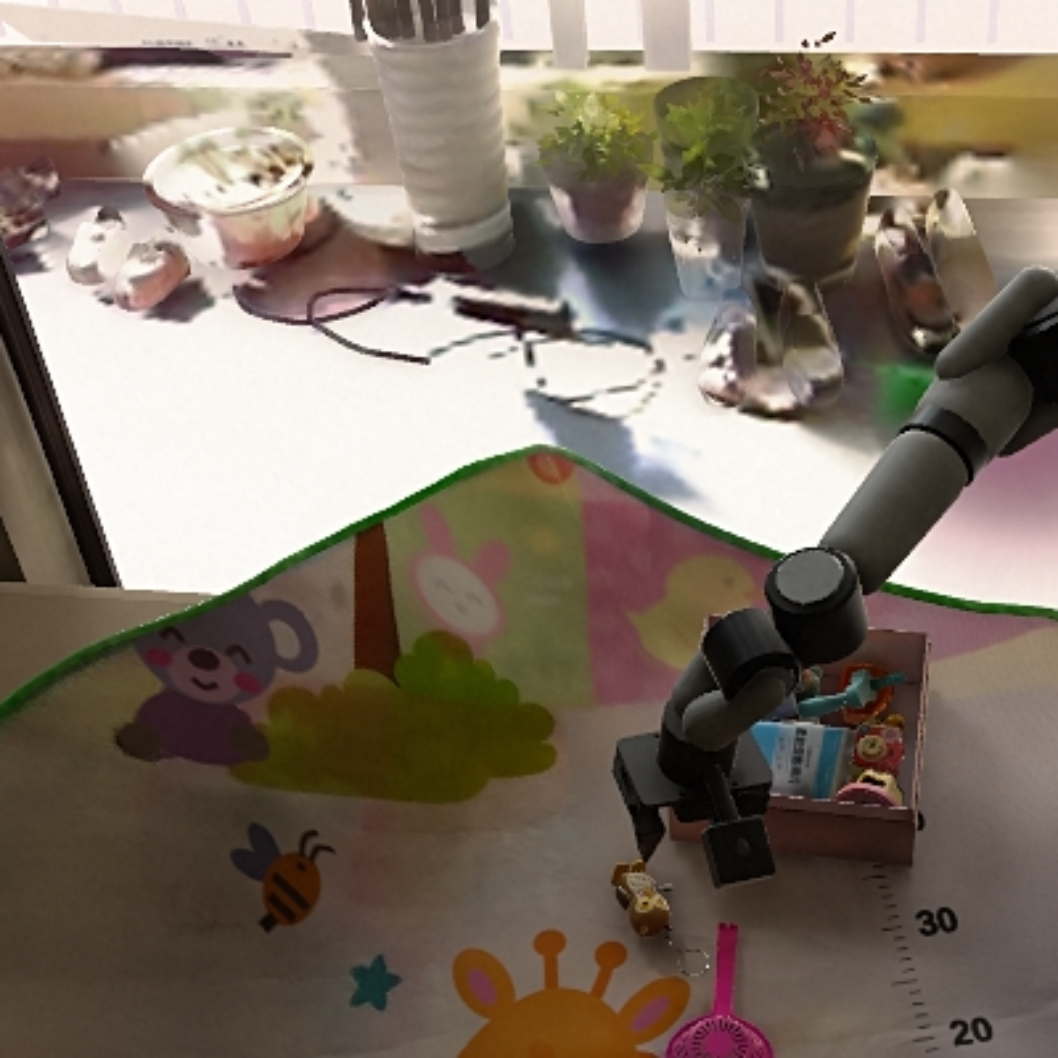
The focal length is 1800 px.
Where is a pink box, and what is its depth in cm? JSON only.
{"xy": [892, 847], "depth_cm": 144.7}
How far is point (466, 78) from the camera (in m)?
2.868
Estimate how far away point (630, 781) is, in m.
1.292
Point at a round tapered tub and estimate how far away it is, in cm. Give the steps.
Location: (257, 218)
Edge pixels: (146, 198), (306, 198)
Apparent size = 306 − 146 = 160 px
Physical size ≈ 27.2 cm
Distance from the camera = focal length × physical size / apparent size = 1800 × 27.2 / 160 = 306.0 cm
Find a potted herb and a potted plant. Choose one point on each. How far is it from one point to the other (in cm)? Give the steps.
Potted herb: pixel (588, 160), depth ≈ 307.2 cm
Potted plant: pixel (818, 189), depth ≈ 282.4 cm
Difference across the image ≈ 37.7 cm
Depth difference = 307.2 − 282.4 = 24.8 cm
Total distance = √(difference across the image² + depth difference²) = √(37.7² + 24.8²) = 45.1 cm
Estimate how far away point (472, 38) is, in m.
2.827
